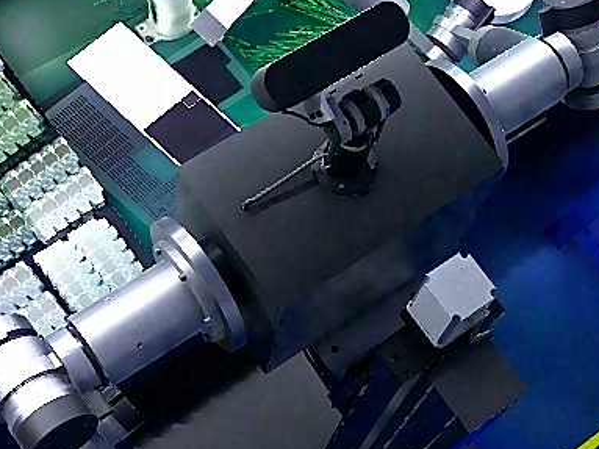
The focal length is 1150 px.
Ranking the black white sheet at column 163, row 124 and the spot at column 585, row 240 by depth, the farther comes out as the spot at column 585, row 240.
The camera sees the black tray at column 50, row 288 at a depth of 5 ft.
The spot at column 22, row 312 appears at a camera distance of 5 ft.
